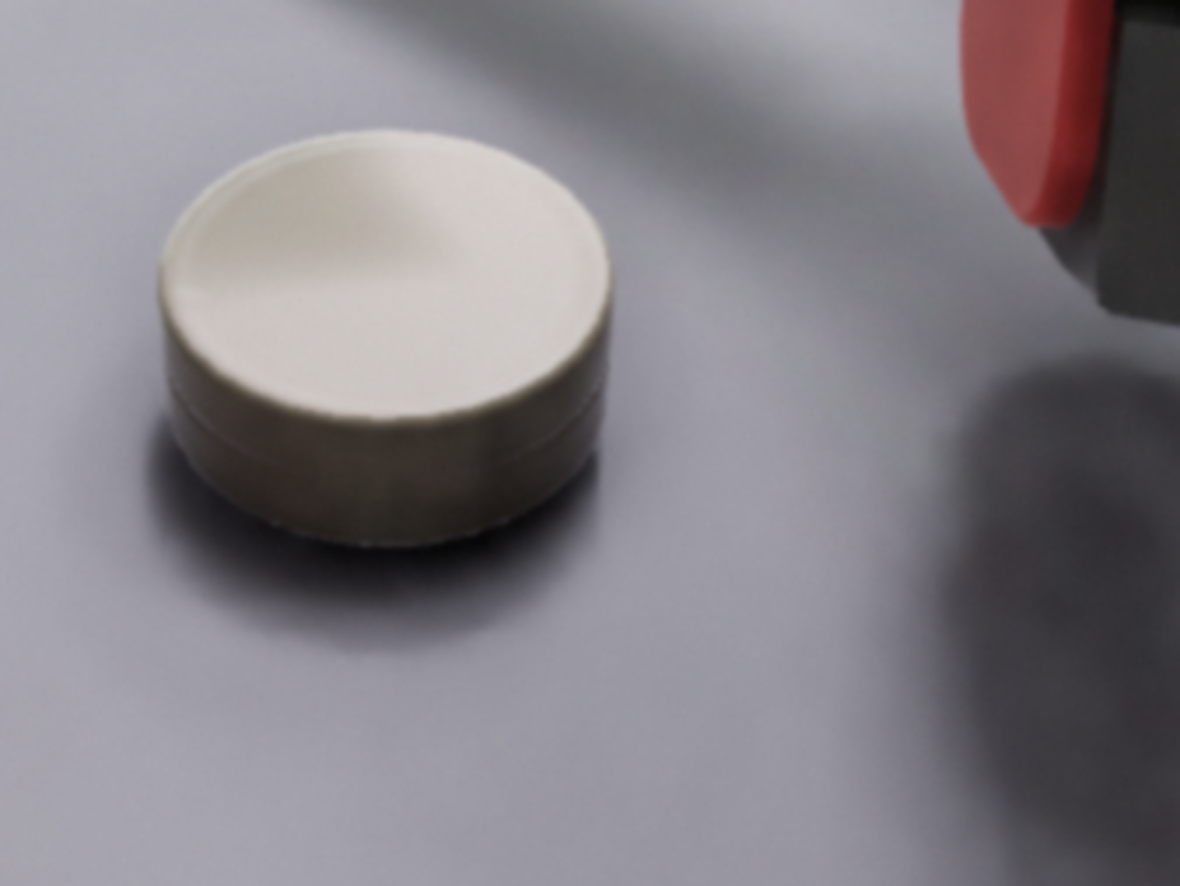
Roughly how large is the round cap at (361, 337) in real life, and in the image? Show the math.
Actual size ≈ 3.2 cm
Edges: (161, 337), (612, 337)
Size in the image = 612 − 161 = 451 px
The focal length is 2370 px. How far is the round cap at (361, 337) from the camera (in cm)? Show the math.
Depth = focal length × actual size ÷ size in the image = 2370 × 3.2 ÷ 451 = 16.8 cm
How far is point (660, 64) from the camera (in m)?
0.21
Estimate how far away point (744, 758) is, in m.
0.15
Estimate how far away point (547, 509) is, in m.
0.17
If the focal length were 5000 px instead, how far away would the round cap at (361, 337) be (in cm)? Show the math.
Depth = focal length × actual size ÷ size in the image = 5000 × 3.2 ÷ 451 = 35.5 cm
